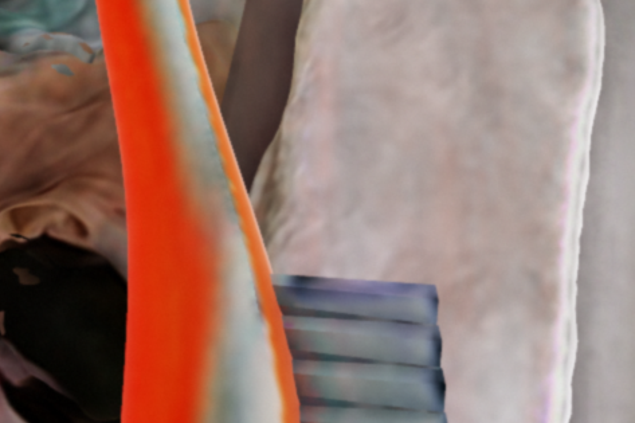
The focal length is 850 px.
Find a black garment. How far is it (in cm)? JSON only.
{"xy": [69, 351], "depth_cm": 30.9}
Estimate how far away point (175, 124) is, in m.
0.126
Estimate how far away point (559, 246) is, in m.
0.226
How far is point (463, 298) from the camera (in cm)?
21.9
